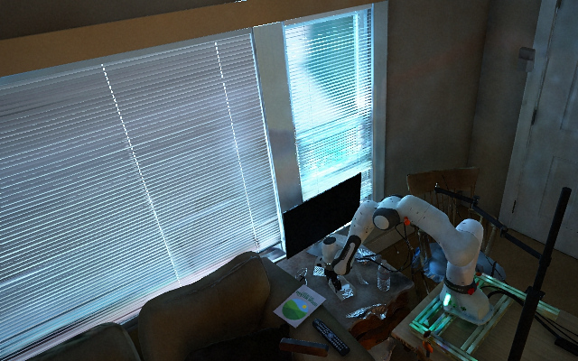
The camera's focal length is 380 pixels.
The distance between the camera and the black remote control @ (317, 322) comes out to 173 cm.
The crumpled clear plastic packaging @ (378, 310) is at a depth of 194 cm.
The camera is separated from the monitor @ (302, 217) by 216 cm.
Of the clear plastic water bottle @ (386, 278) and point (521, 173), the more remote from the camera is point (521, 173).
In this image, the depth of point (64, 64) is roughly 146 cm.
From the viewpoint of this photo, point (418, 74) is 259 cm away.
